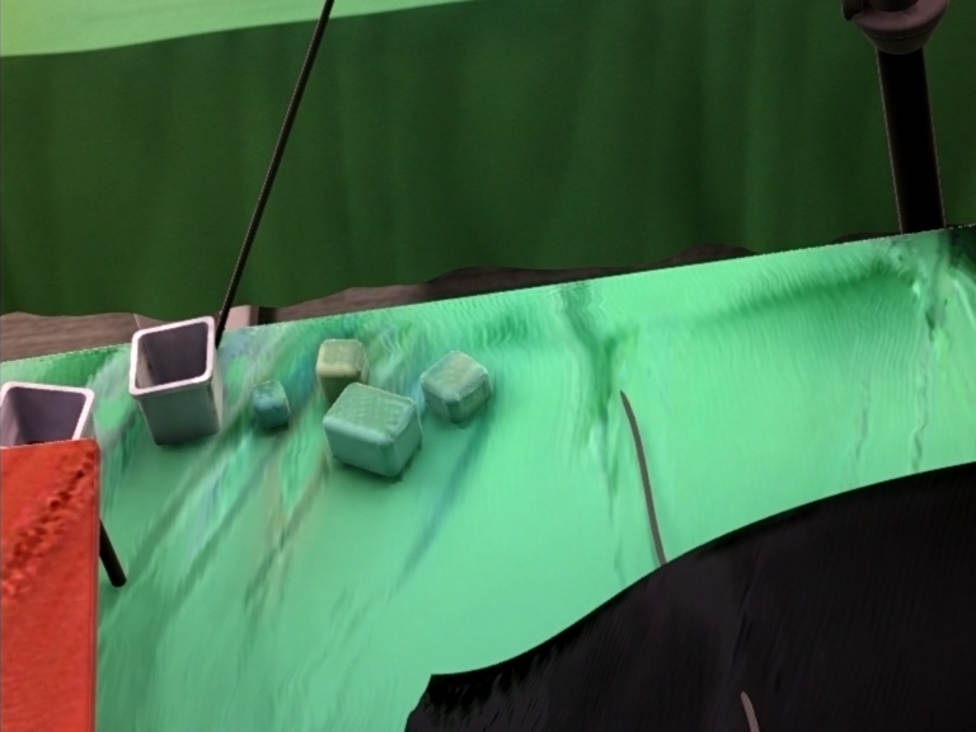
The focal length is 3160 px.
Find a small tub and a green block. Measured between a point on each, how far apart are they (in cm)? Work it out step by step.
Small tub: at (181, 376), depth ≈ 171.9 cm
Green block: at (365, 422), depth ≈ 163.9 cm
Offset across the image ≈ 10.6 cm
Depth offset = 171.9 - 163.9 = 8.0 cm
Straight-line distance = sqrt(offset across the image^2 + depth offset^2) = sqrt(10.6^2 + 8.0^2) = 13.3 cm
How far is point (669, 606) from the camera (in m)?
1.534
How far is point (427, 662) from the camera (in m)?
1.567
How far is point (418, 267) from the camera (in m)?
2.220
